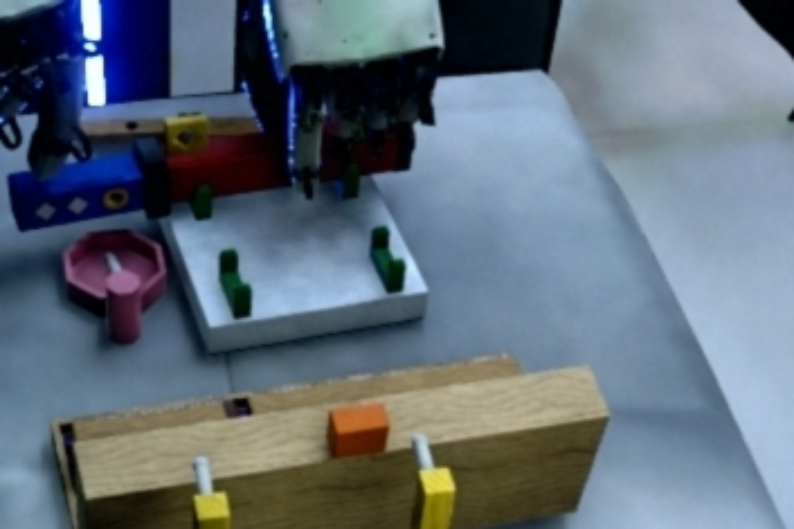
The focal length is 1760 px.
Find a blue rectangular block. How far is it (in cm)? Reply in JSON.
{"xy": [79, 201], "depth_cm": 99.1}
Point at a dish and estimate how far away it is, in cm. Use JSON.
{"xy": [102, 293], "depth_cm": 98.9}
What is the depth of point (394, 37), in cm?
93.7
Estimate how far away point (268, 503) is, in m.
0.84
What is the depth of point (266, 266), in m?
1.01
